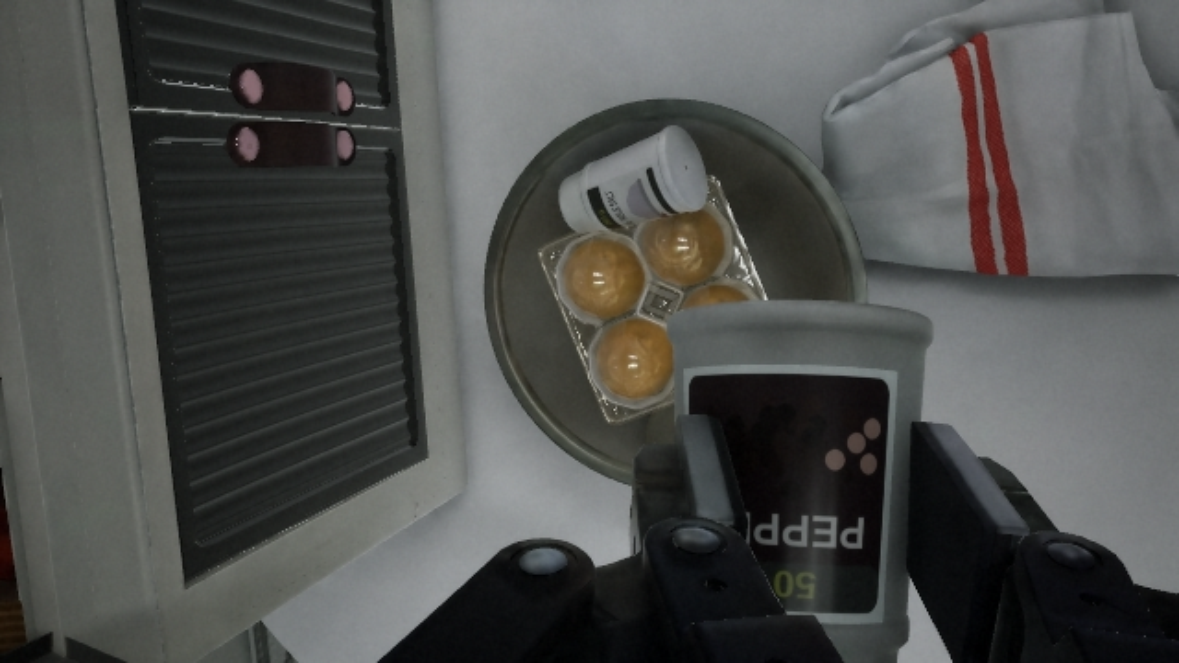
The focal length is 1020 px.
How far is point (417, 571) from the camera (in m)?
0.690
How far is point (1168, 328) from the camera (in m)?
0.511
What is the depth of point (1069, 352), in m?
0.529
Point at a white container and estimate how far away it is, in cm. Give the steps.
Position in the image: (638, 197)
Opposite edges: (558, 197), (703, 163)
Size in pixels = √((703 − 558)² + (197 − 163)²) = 149 px
Real size ≈ 7.6 cm
Distance from the camera = focal length × real size ÷ size in pixels = 1020 × 7.6 ÷ 149 = 52.0 cm
